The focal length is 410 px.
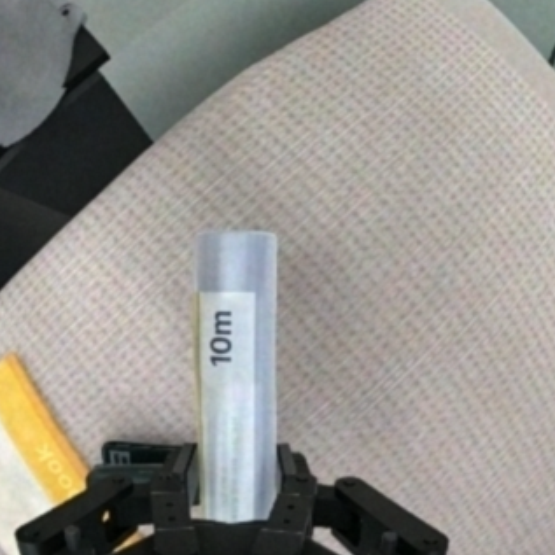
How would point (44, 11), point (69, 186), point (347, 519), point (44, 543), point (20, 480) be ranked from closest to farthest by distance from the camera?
point (44, 543) < point (347, 519) < point (44, 11) < point (20, 480) < point (69, 186)

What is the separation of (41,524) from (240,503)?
0.293ft

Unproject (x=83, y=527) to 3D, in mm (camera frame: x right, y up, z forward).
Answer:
(-63, -85, 110)

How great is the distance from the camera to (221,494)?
16.5 cm

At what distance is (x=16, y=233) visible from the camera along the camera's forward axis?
84.2 centimetres

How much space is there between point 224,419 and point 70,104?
11.35 inches

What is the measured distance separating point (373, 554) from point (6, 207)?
3.418 feet

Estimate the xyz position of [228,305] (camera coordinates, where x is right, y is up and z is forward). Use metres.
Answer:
(-0.020, -0.011, 0.165)

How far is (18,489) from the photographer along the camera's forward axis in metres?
0.274

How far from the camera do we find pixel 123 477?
141mm

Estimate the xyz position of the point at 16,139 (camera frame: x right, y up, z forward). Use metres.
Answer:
(-0.218, 0.114, 0.282)

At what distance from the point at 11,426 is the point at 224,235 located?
26.8cm

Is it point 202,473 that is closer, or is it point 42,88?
point 202,473

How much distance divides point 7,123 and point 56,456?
272 mm

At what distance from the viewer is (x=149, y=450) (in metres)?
0.276

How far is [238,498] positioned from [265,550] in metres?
0.076

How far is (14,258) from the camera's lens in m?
0.840

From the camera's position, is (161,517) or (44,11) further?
(44,11)

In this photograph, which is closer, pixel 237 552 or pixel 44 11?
pixel 237 552

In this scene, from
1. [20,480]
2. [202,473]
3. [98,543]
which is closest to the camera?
[98,543]

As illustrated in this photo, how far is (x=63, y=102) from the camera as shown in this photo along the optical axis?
11.62 inches

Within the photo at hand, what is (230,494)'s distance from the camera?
0.539ft

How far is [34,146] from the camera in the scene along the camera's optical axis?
303 millimetres
